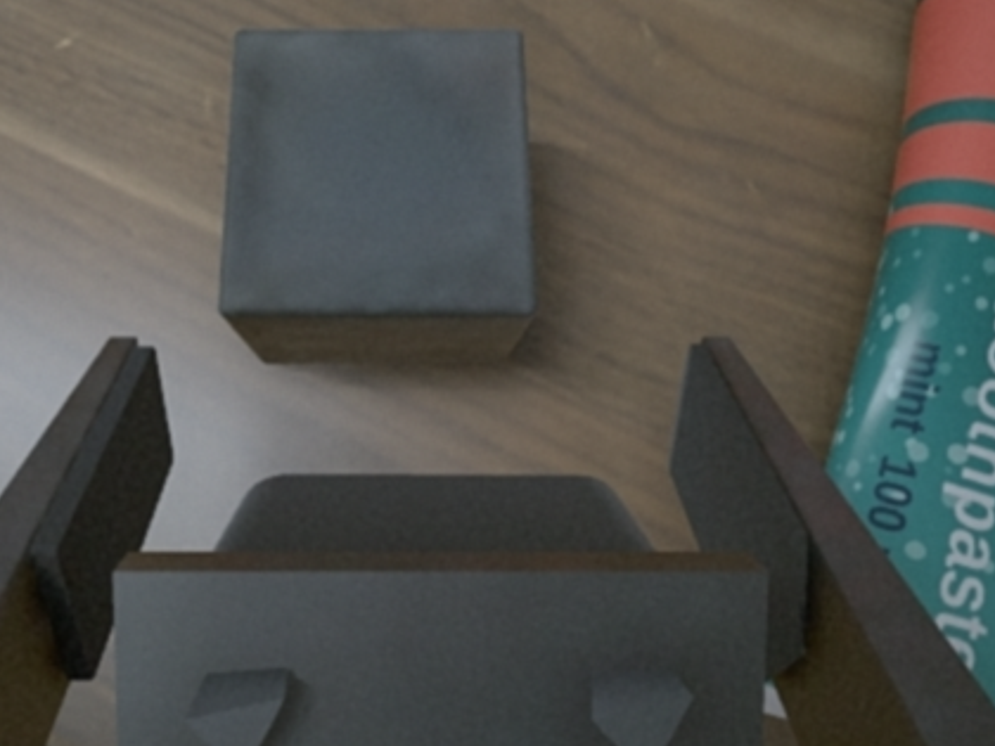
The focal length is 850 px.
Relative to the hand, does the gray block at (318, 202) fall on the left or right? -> Looks like left.
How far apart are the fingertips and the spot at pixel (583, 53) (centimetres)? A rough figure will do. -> It measures 12 cm.
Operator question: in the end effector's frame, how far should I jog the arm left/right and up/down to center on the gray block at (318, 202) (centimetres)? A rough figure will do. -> Go 2 cm left and 2 cm up.
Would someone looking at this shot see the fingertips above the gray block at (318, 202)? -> No.
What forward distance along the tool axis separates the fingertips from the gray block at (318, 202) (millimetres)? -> That'd be 29 mm.
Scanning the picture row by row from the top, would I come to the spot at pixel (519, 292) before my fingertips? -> Yes.
